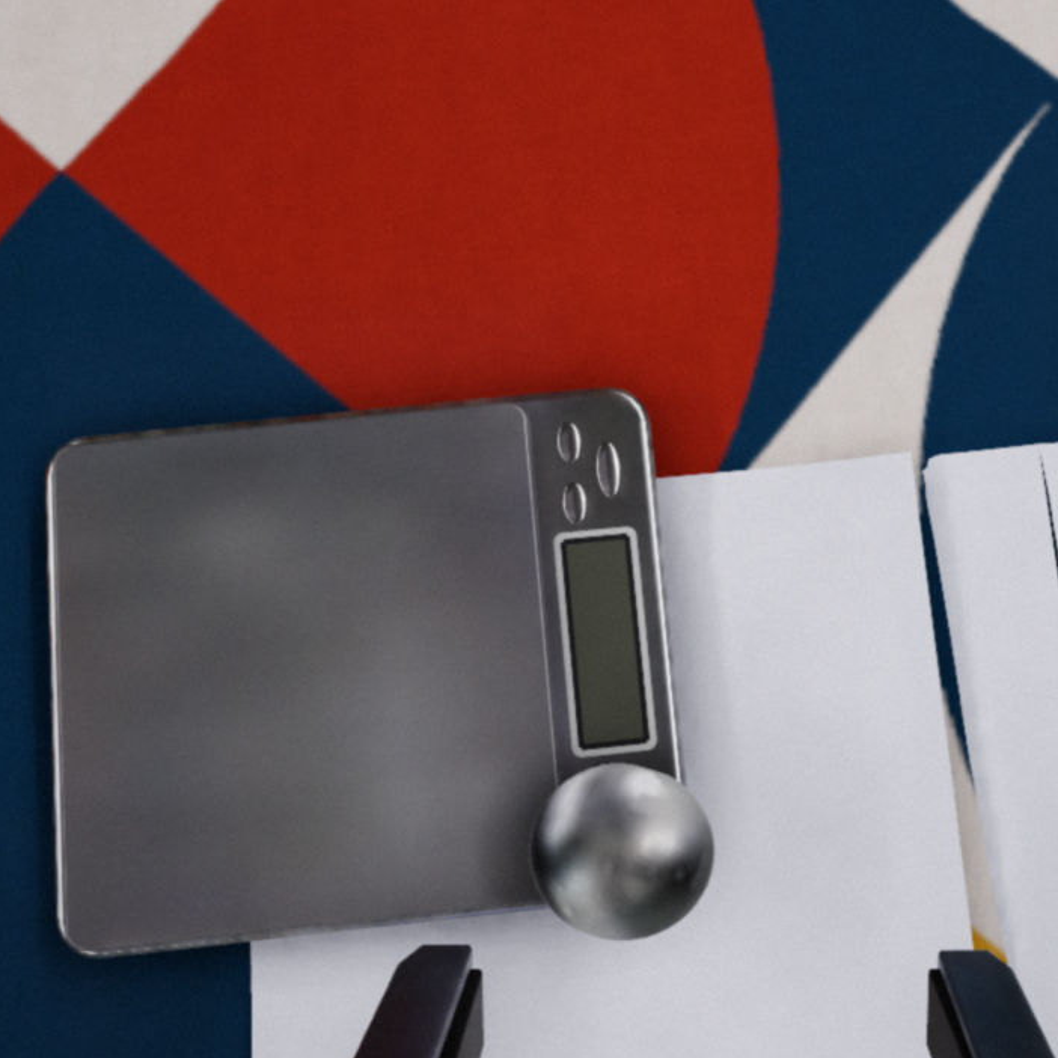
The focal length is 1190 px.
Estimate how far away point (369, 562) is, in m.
0.244
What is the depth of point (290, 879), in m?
0.234
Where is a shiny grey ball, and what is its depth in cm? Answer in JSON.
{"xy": [606, 832], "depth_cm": 21.1}
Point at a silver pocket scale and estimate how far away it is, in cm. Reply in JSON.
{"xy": [455, 650], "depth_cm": 24.1}
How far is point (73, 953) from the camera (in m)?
0.249
